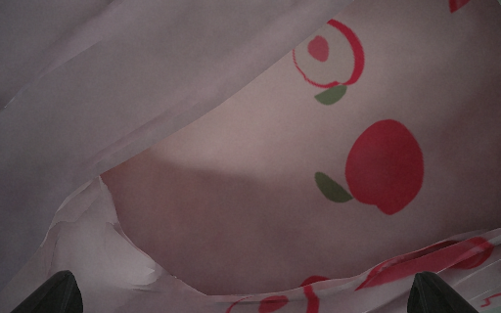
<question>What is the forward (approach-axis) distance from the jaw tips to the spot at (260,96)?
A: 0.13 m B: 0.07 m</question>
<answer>A: 0.13 m</answer>
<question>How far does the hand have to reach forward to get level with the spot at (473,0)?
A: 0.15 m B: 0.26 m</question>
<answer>A: 0.15 m</answer>
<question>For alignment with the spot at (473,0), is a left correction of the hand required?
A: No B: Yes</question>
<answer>A: No</answer>
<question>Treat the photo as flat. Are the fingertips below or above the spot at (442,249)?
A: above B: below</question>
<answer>B: below</answer>
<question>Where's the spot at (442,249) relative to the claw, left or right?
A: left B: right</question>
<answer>B: right</answer>
